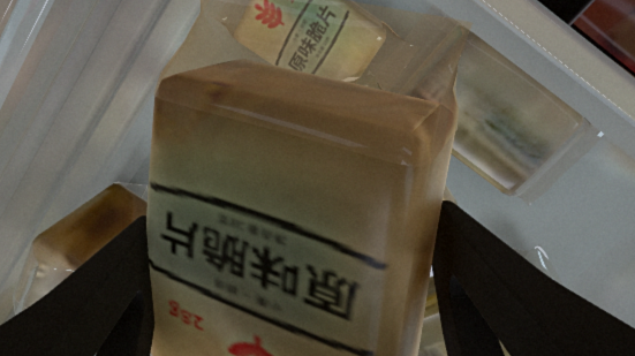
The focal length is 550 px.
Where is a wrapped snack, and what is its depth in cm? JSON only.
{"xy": [269, 126], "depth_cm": 8.7}
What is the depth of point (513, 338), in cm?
7.4
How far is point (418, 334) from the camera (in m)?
0.112
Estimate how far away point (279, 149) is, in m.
0.087
